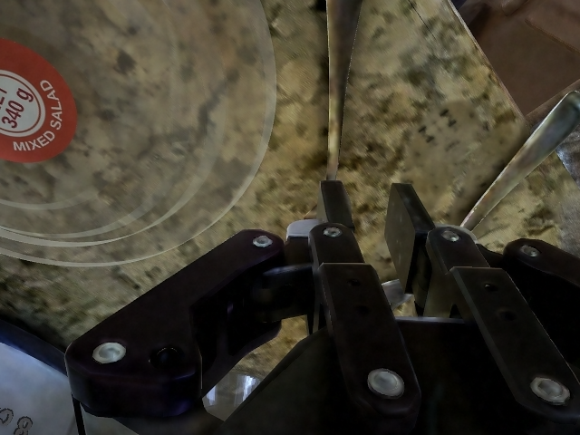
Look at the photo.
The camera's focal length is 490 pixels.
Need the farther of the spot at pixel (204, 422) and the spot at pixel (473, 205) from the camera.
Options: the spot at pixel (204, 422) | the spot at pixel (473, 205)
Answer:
the spot at pixel (473, 205)
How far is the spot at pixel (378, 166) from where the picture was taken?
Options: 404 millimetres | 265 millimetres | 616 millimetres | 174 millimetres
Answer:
265 millimetres
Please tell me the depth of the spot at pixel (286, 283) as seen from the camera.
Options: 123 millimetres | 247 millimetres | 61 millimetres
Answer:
123 millimetres
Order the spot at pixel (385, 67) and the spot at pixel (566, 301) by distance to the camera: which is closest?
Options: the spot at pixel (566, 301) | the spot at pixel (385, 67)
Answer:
the spot at pixel (566, 301)
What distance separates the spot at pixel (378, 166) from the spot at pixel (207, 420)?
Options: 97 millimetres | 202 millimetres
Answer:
202 millimetres
